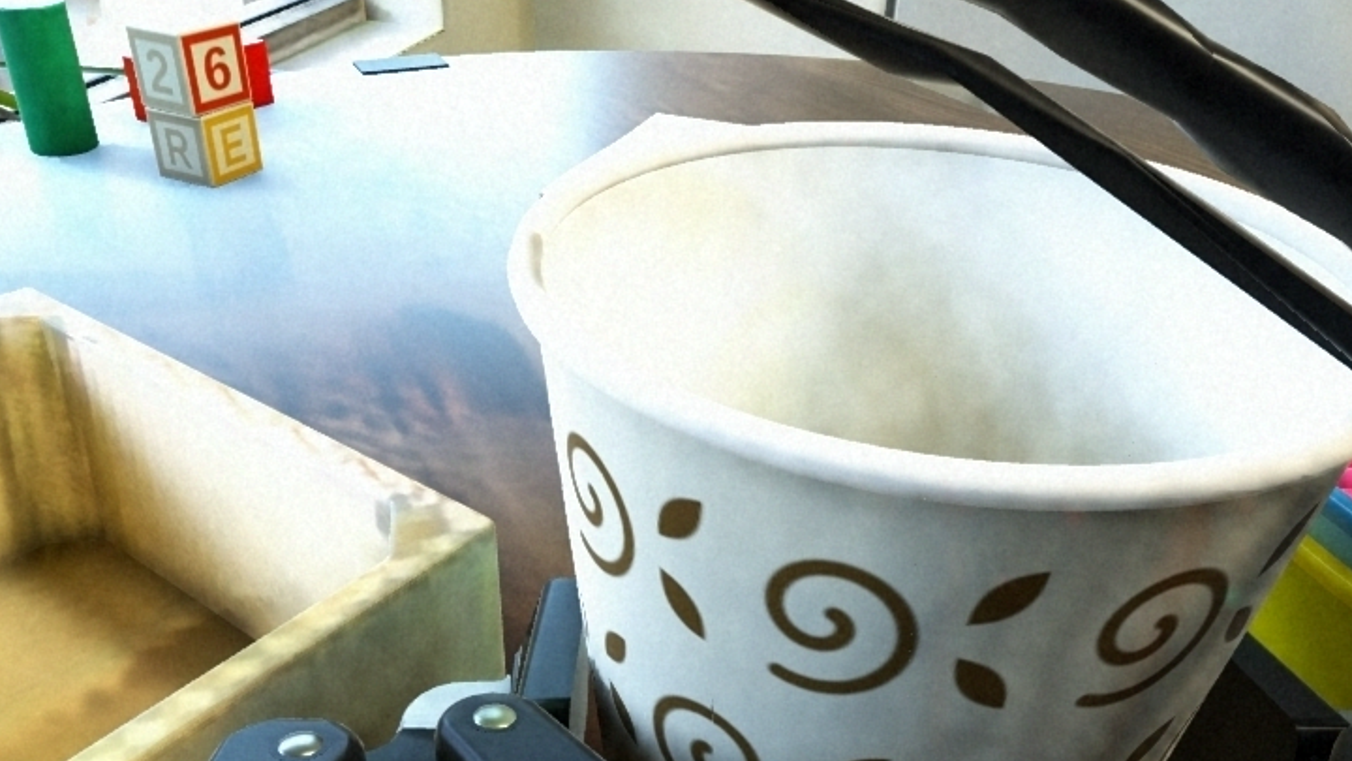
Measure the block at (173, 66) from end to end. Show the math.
Physical size ≈ 4.2 cm
Edges: (135, 75), (243, 52)
Apparent size = √((243 - 135)² + (75 - 52)²) = 110 px
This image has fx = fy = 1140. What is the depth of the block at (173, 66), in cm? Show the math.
Distance = focal length · physical size / apparent size = 1140 · 4.2 / 110 = 43.5 cm
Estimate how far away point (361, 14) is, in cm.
155.2
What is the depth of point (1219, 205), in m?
0.131
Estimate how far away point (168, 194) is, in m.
0.452
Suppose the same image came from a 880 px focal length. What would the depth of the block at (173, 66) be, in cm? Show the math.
Distance = focal length · physical size / apparent size = 880 · 4.2 / 110 = 33.6 cm
